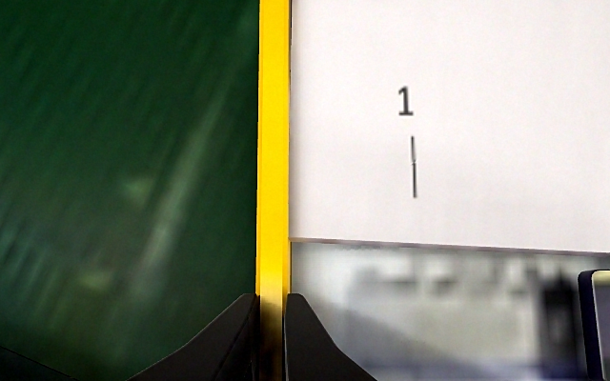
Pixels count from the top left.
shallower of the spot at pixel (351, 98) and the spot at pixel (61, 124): The spot at pixel (351, 98)
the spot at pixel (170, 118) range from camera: 17 cm
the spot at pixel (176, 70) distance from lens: 18 cm
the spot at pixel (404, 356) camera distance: 13 cm
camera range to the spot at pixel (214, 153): 17 cm
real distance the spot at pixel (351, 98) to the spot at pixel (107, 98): 9 cm
